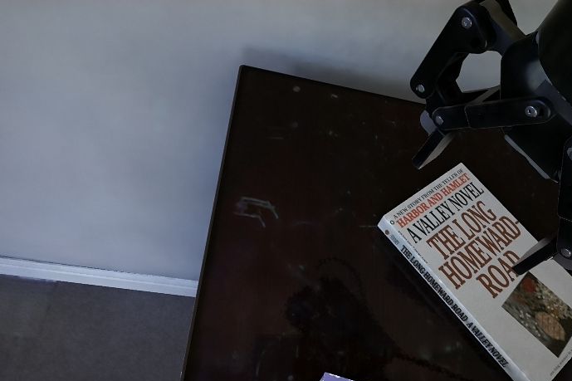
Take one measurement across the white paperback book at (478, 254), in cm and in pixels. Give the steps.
Actual size ≈ 17.7 cm
Edge pixels: (421, 189), (570, 358)
Size in the image = √((570 − 421)² + (358 − 189)²) = 225 px
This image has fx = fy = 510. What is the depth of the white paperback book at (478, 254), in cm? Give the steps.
Distance from the camera = focal length × actual size / size in the image = 510 × 17.7 / 225 = 40.1 cm
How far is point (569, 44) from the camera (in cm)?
18.2
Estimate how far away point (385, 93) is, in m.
0.572
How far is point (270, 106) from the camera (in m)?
0.478
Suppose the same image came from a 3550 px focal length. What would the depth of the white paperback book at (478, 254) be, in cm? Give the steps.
Distance from the camera = focal length × actual size / size in the image = 3550 × 17.7 / 225 = 279.3 cm
